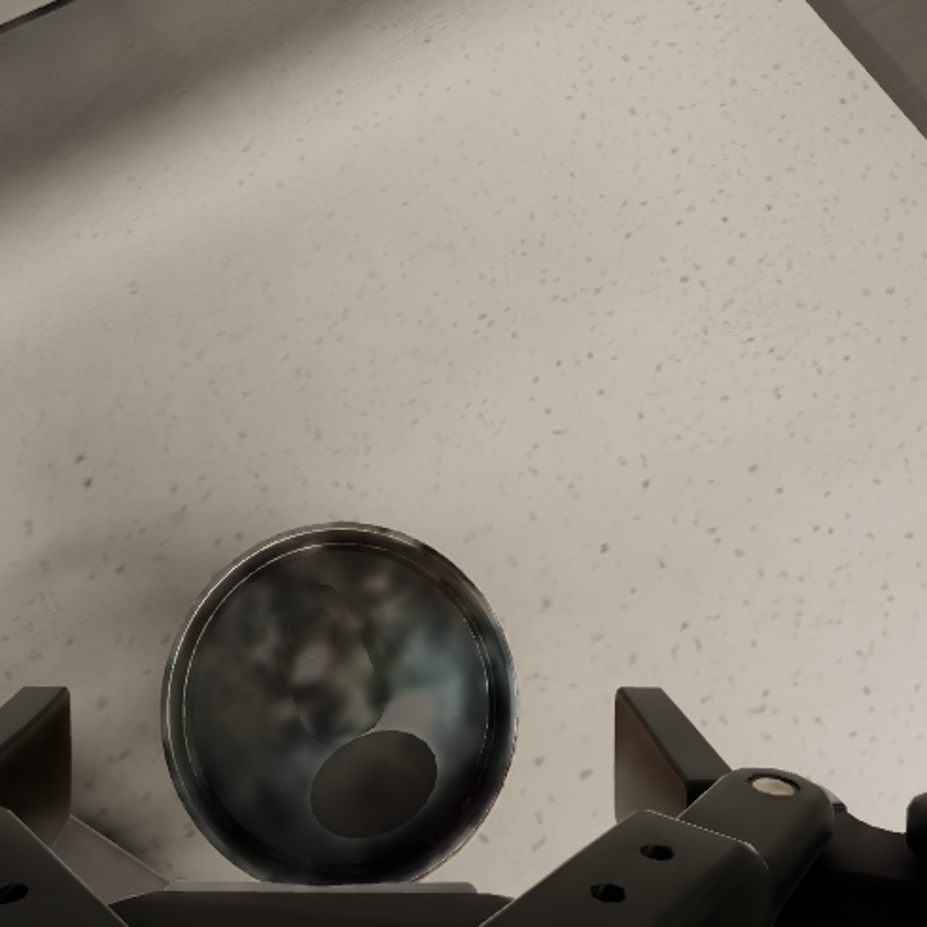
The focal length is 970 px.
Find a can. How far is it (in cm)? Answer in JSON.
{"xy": [284, 674], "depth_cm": 15.0}
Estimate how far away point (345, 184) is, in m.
0.294
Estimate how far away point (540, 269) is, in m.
0.285
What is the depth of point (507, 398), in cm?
27.2
